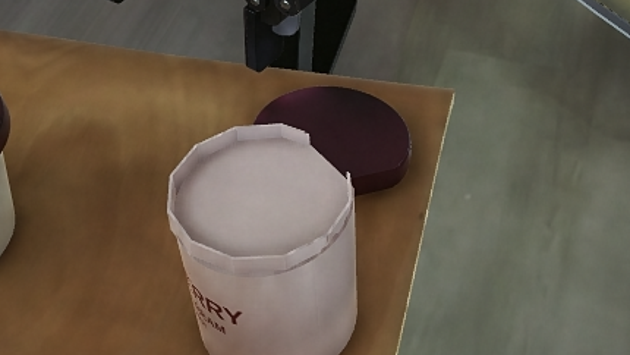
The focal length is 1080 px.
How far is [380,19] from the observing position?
1744 mm

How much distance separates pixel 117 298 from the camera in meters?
0.59

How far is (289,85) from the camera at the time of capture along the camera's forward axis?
70.4 centimetres

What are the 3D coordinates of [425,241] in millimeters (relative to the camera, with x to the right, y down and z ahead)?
(140, 81, 1416)

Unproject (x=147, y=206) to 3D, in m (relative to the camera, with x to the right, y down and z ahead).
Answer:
(-0.100, 0.017, 0.637)

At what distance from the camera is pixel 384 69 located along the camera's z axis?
5.435 ft

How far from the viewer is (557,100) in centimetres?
161.4

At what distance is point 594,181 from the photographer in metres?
1.50

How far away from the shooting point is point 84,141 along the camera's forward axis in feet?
2.18

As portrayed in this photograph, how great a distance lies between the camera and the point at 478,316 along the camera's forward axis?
133.4cm

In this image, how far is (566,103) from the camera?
1610 mm
